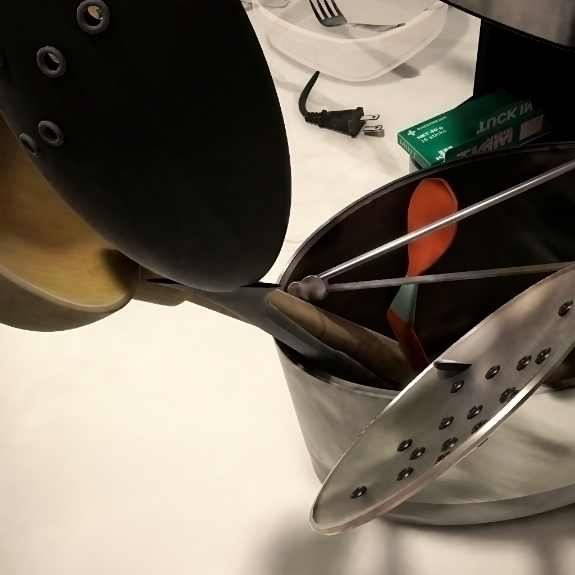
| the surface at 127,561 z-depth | 38 cm |
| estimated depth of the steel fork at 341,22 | 69 cm |
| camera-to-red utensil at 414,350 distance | 36 cm |
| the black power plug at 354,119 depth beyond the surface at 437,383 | 40 cm |
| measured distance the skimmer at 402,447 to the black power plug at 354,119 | 45 cm |
